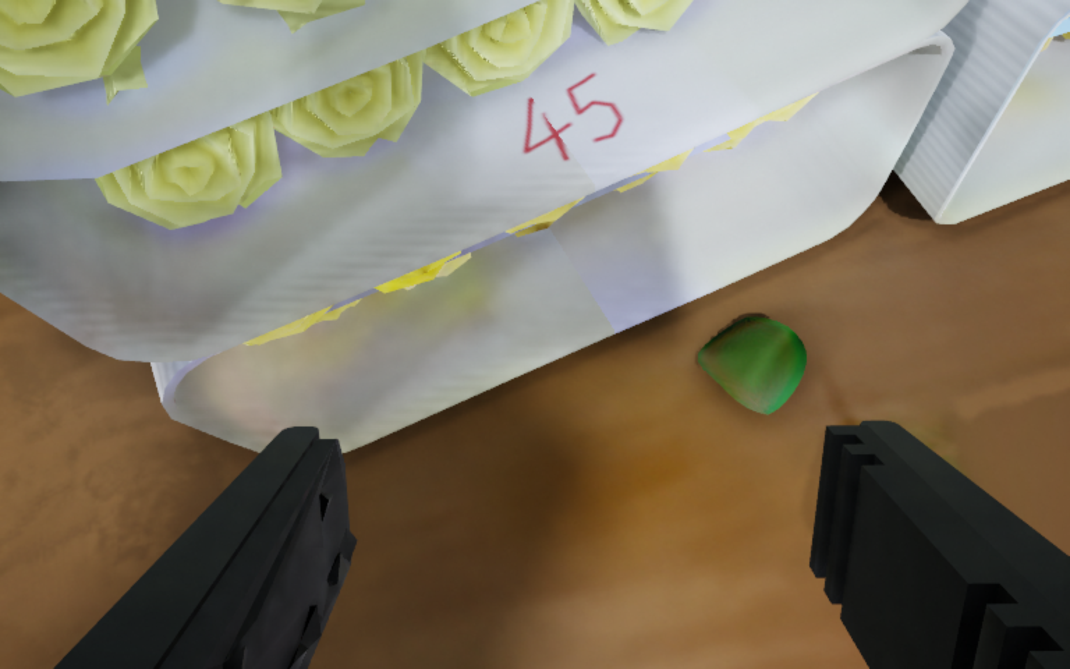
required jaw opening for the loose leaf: 1.1 inches
